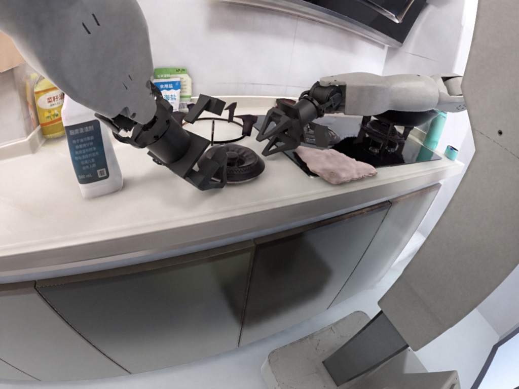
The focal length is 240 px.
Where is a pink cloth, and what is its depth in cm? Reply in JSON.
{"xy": [327, 160], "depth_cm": 51.4}
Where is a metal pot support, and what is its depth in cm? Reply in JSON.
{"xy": [252, 119], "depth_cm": 61.8}
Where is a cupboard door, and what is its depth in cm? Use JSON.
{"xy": [286, 276], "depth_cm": 61.7}
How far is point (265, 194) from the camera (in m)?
0.432
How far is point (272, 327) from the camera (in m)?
0.854
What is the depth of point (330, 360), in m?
0.682
